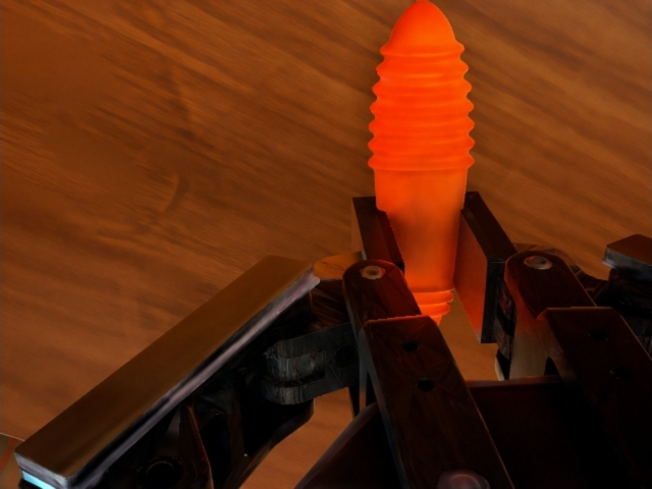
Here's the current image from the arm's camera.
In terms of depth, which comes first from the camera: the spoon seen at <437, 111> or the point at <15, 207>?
spoon seen at <437, 111>
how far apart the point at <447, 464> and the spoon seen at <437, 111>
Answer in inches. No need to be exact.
3
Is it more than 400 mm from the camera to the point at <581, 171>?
No.
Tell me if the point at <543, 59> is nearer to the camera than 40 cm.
Yes.
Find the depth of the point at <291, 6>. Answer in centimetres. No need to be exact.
18
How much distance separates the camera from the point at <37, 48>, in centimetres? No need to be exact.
18
